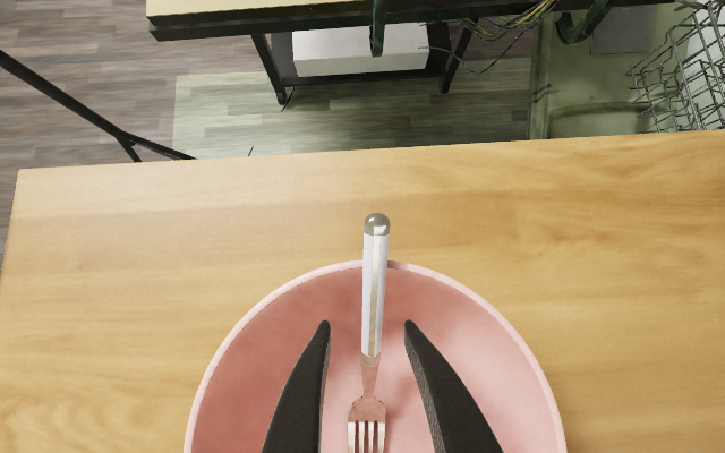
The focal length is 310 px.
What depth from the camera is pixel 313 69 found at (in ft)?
3.73

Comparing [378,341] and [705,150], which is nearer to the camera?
[378,341]

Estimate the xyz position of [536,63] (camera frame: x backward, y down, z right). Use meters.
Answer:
(-0.820, -0.428, 0.458)

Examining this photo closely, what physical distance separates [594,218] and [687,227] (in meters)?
0.08

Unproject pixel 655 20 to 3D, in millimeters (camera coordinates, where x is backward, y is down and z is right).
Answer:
(-773, -510, 726)

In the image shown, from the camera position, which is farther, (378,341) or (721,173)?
(721,173)

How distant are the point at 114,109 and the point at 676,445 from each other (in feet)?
5.78

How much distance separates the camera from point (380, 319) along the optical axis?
0.591 ft

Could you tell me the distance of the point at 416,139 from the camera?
4.142 feet

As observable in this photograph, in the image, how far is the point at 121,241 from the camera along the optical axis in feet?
0.89

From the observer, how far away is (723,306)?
26.3cm

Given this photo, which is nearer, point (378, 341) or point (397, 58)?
point (378, 341)

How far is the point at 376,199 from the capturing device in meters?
0.28

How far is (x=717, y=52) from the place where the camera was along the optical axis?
811mm

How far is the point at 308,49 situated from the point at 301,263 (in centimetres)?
106.3

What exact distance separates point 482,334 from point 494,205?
0.12 metres

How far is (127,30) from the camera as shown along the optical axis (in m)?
1.36
